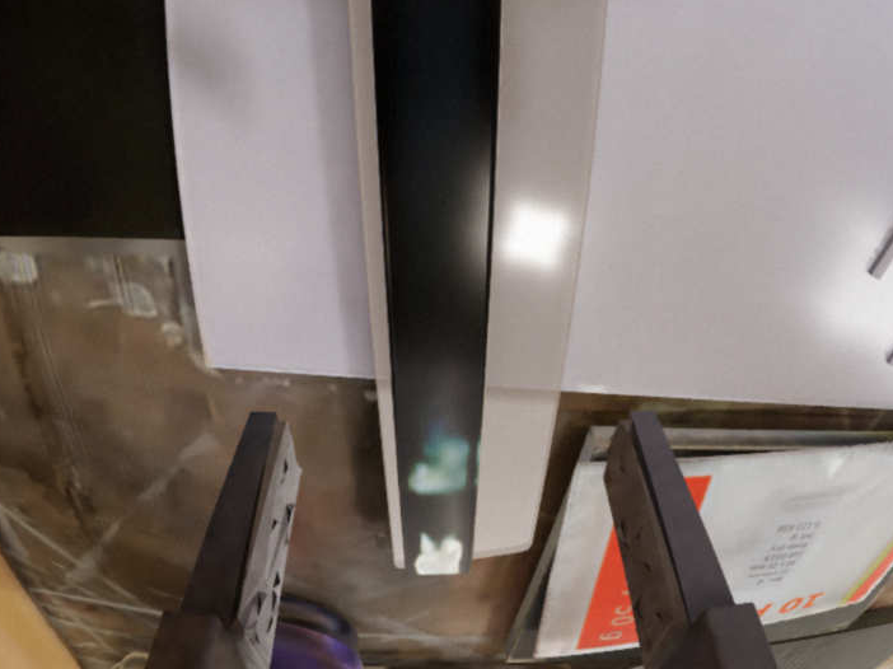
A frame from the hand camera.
lateral move to align with the surface at (347, 78) (cm): left by 2.3
the surface at (347, 78) depth along approach from fingertips (cm): 7.4
the surface at (122, 145) separation from fingertips (cm): 11.7
